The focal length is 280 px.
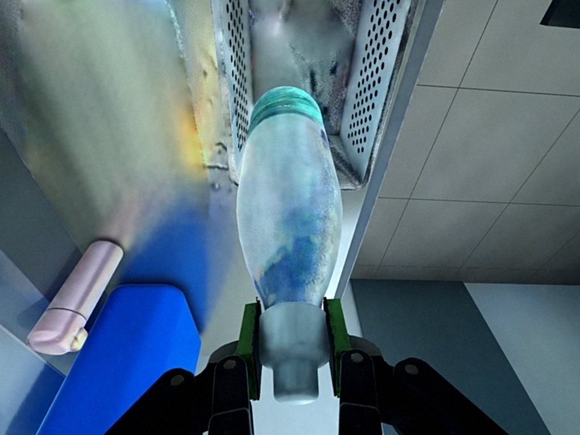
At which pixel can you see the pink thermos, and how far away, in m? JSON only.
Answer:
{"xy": [85, 280], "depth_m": 0.486}

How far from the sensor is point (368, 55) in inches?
12.08

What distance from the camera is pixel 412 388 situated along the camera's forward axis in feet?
0.305

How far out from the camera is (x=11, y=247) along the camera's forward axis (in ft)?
1.358

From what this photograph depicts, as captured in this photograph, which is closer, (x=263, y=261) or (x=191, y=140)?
(x=263, y=261)

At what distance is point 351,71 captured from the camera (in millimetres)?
357

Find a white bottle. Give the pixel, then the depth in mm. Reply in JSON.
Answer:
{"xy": [277, 177], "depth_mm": 172}

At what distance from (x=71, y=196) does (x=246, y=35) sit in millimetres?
407

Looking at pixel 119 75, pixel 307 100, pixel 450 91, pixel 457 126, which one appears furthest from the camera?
pixel 457 126

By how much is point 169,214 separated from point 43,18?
303 mm

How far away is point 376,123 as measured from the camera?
0.299 m

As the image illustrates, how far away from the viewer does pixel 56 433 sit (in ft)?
1.416

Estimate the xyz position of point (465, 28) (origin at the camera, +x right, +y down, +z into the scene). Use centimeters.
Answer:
(68.4, -73.9, 109.8)

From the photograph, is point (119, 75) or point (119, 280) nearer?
point (119, 75)

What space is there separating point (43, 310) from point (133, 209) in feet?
0.751

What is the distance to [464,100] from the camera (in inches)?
50.56

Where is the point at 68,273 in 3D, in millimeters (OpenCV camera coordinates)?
(-425, 107, 541)

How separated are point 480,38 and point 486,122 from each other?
0.393 metres

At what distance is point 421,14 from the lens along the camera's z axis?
1.068ft
